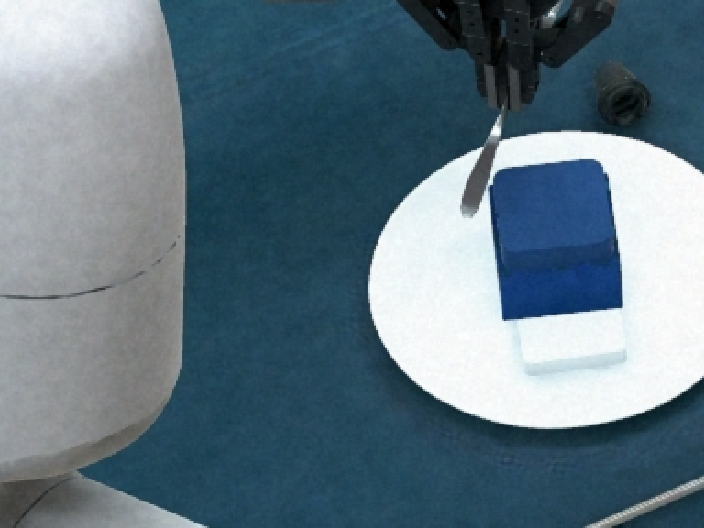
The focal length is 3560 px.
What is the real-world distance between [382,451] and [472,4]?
24.1 cm

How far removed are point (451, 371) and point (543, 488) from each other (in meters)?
0.088

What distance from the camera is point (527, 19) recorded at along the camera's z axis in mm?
1858

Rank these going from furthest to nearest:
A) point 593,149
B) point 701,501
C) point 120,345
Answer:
point 593,149 > point 701,501 > point 120,345

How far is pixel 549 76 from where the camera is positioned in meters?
2.047

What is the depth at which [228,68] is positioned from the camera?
2074 mm

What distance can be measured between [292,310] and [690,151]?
0.802 feet

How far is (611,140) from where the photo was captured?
1.987 meters

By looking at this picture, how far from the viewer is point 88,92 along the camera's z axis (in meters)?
1.231

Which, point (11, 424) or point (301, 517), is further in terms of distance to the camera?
point (301, 517)

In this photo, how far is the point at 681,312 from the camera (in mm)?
1922

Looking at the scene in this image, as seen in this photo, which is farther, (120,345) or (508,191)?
(508,191)

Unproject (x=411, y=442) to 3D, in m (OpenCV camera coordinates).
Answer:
(0.032, 0.095, 1.888)

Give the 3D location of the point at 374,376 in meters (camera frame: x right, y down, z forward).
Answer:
(0.012, 0.061, 1.919)

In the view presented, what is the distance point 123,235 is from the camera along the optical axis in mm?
1265

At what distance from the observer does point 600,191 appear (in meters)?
1.913

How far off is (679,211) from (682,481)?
0.580 feet

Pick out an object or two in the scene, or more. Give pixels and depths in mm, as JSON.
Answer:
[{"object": "blue block", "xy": [571, 220], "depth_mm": 1902}, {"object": "silver fork", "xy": [473, 202], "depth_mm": 1891}, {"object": "white eraser block", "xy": [591, 341], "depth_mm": 1901}]
